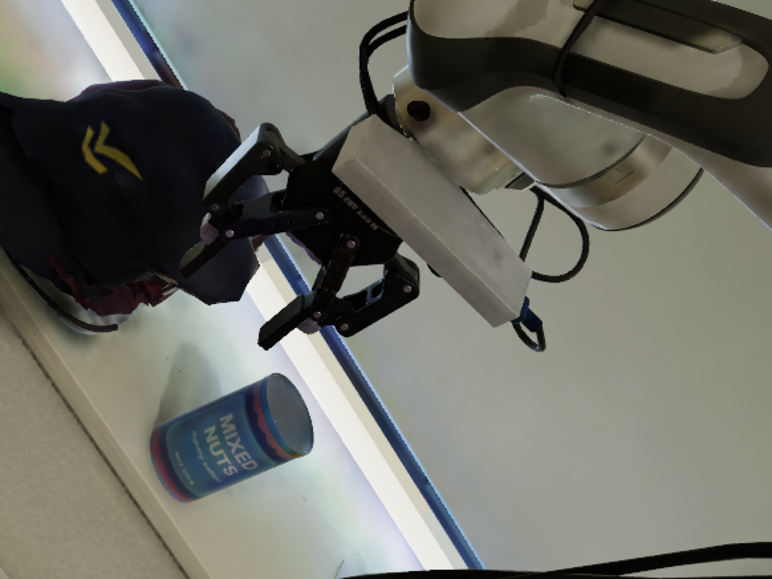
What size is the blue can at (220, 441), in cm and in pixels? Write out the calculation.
Physical size ≈ 13.6 cm
Opposite edges: (155, 469), (307, 406)
Apparent size = sqrt((307 - 155)^2 + (469 - 406)^2) = 165 px
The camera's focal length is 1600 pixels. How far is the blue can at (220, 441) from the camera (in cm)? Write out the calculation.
Depth = focal length * physical size / apparent size = 1600 * 13.6 / 165 = 131.9 cm
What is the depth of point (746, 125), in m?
0.641
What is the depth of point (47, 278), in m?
1.228
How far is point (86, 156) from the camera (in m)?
1.211
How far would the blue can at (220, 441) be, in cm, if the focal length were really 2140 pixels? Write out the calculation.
Depth = focal length * physical size / apparent size = 2140 * 13.6 / 165 = 176.4 cm
